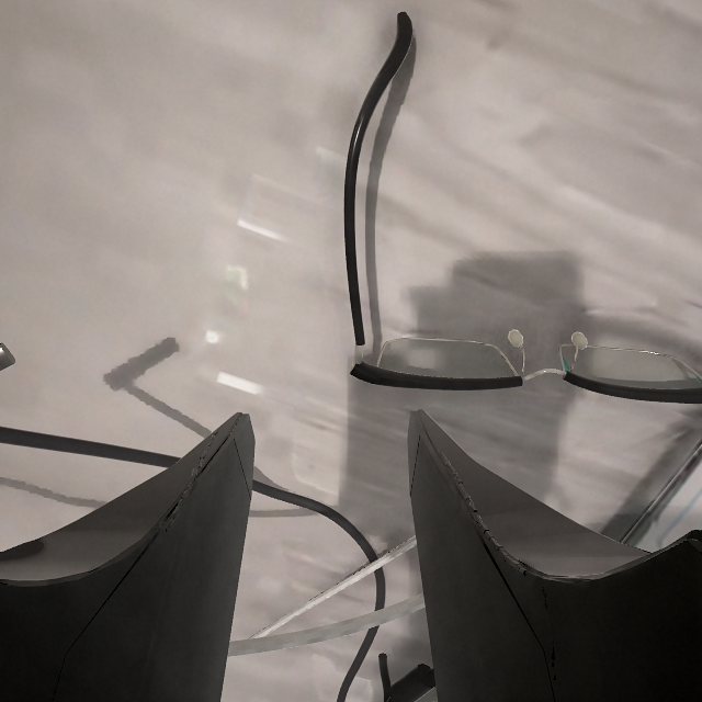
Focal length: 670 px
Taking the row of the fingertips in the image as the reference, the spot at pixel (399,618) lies below it.
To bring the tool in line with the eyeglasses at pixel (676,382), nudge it right.
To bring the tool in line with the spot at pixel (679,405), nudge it right.
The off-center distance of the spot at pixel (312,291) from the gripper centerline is 0.4 inches to the left.
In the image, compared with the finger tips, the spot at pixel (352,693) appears lower.
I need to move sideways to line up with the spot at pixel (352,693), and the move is 0.2 inches to the right.
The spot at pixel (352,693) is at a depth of 15.0 inches.
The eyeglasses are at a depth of 9.7 inches.
